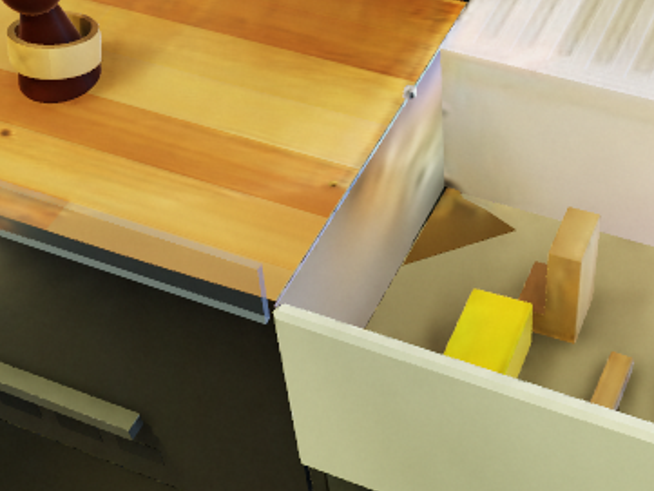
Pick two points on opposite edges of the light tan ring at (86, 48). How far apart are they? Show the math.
Actual size ≈ 4.2 cm
Opposite edges: (7, 54), (101, 39)
Apparent size = √((101 - 7)² + (54 - 39)²) = 95 px
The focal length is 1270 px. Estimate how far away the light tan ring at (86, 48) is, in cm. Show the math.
Depth = focal length · actual size / apparent size = 1270 · 4.2 / 95 = 56.1 cm
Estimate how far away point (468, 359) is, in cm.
54.2
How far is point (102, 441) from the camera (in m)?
0.687
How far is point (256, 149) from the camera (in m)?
0.548
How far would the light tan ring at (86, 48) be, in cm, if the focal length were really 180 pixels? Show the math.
Depth = focal length · actual size / apparent size = 180 · 4.2 / 95 = 8.0 cm
